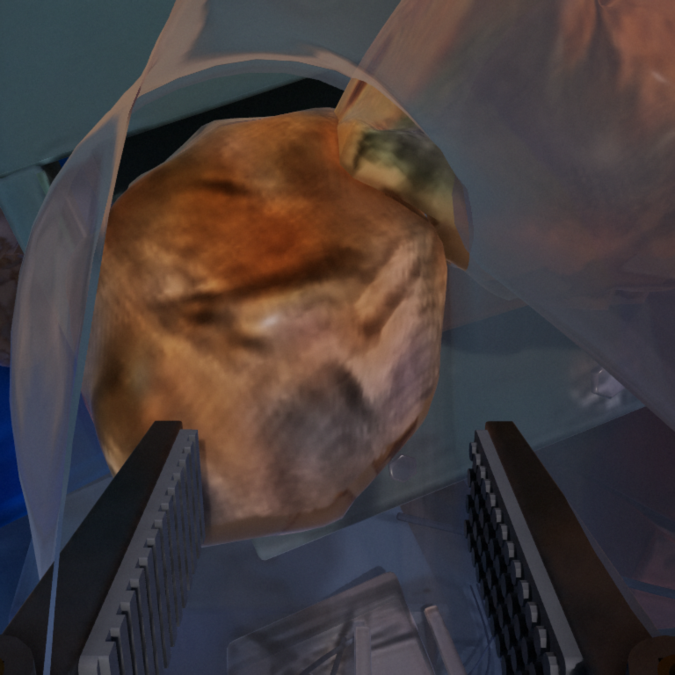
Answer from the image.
Judging from the image, how far is the spot at pixel (272, 412) from the spot at pixel (577, 579) (millimeters)? Leave out the unit.
82

How far off is the spot at pixel (577, 579) from whoever took this picture (millimeters)? Leave out the unit.
87

I'm trying to tell which is farther from the camera, the spot at pixel (272, 412) or the spot at pixel (96, 591).
spot at pixel (272, 412)

How far is it from the spot at pixel (90, 395) over to the spot at pixel (295, 359) (millimeters)? Leave out the unit.
48

Which one is farther, camera-wise: the spot at pixel (139, 656) or the spot at pixel (90, 395)?
spot at pixel (90, 395)

distance camera the spot at pixel (295, 359)
(Unit: millimeters) Leave out the unit.
154

